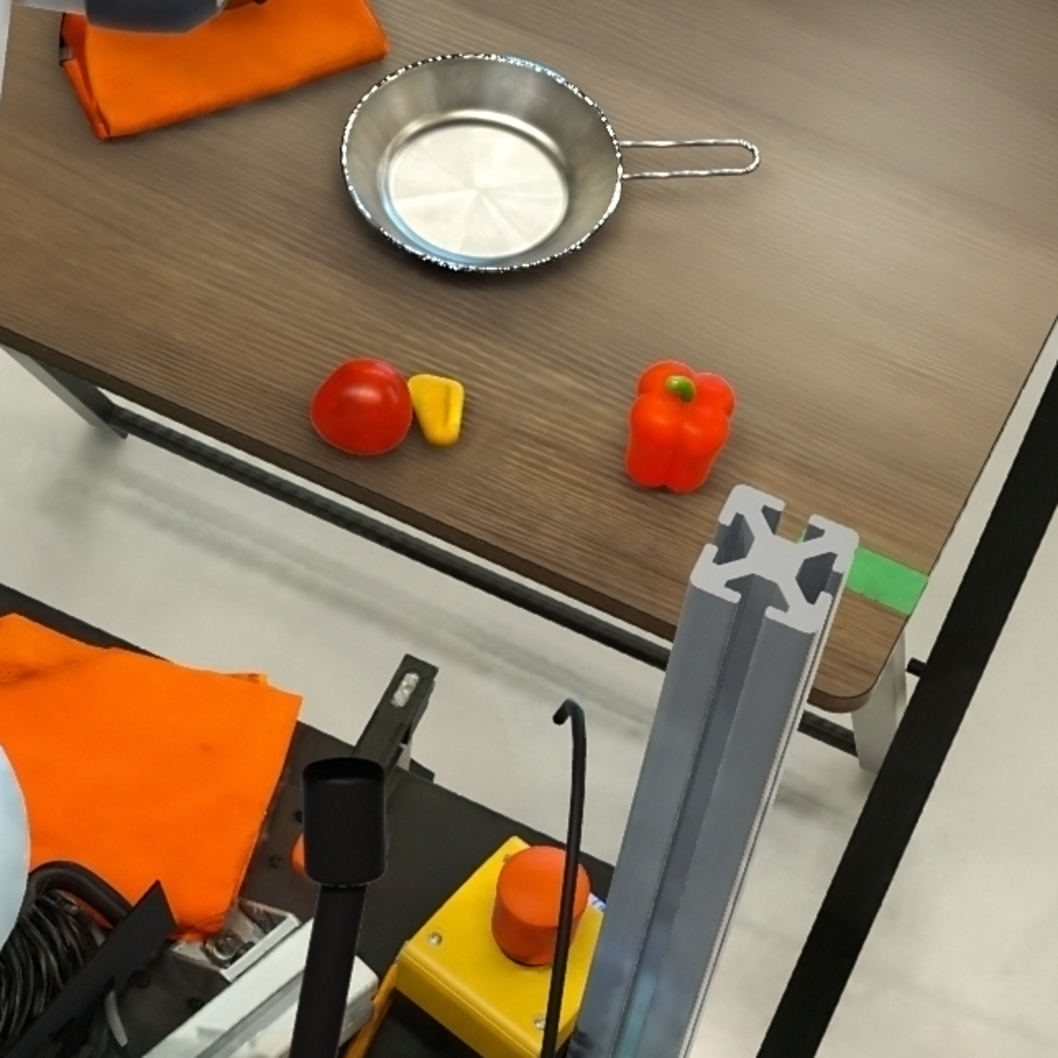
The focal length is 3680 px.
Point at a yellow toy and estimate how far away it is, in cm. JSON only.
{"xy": [441, 398], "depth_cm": 171.7}
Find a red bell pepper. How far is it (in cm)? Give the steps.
Position in the image: (667, 450)
Edge pixels: (663, 484), (693, 371)
Size in pixels = √((693 - 663)² + (484 - 371)²) = 117 px
Physical size ≈ 5.7 cm
Depth = focal length · physical size / size in pixels = 3680 · 5.7 / 117 = 179.3 cm
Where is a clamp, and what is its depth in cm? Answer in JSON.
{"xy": [416, 677], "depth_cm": 158.7}
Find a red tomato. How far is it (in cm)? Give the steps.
Position in the image: (358, 406)
Edge pixels: (343, 450), (386, 363)
Size in pixels = √((386 - 343)² + (450 - 363)²) = 97 px
Physical size ≈ 4.5 cm
Depth = focal length · physical size / size in pixels = 3680 · 4.5 / 97 = 170.7 cm
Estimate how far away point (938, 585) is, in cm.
254.7
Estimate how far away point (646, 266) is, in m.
1.78
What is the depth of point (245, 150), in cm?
180.4
